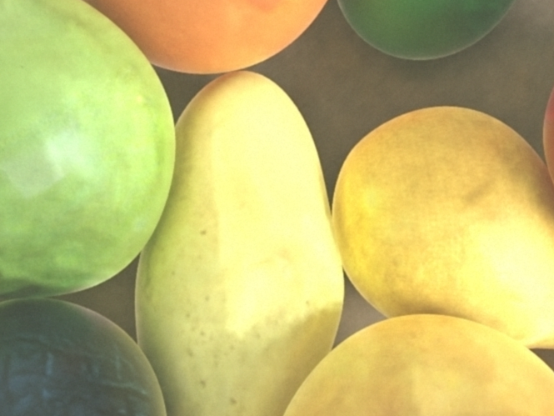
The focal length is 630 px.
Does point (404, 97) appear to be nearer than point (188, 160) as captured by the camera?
No

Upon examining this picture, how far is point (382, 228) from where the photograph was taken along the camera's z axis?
6.21 inches

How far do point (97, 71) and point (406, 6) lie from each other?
87 millimetres

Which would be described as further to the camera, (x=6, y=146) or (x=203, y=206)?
(x=203, y=206)

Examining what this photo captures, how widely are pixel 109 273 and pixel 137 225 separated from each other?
0.60 inches

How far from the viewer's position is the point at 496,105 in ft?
0.703

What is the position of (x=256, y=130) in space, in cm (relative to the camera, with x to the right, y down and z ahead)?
(-0.6, -2.1, 16.8)

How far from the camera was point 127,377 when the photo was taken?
0.133 metres

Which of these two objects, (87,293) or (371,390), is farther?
(87,293)

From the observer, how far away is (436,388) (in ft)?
0.390

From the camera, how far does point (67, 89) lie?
0.407 feet

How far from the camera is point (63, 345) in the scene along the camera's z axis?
0.417 ft

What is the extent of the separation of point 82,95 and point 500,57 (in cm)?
14.7

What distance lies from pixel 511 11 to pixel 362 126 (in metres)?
0.062

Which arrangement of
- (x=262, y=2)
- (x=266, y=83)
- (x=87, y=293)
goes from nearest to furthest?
(x=262, y=2)
(x=266, y=83)
(x=87, y=293)

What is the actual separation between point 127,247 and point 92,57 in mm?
44

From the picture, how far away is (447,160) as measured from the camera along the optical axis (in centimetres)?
15.4

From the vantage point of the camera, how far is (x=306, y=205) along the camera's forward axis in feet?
0.538

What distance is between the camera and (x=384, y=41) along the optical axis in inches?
7.19

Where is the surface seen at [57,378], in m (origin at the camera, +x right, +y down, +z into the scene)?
(-0.042, 0.033, 0.121)

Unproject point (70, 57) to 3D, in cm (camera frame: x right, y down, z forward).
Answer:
(-4.1, -3.0, 12.5)

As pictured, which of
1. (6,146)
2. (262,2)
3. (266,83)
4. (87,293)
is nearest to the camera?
(6,146)

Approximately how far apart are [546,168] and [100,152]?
0.366 feet
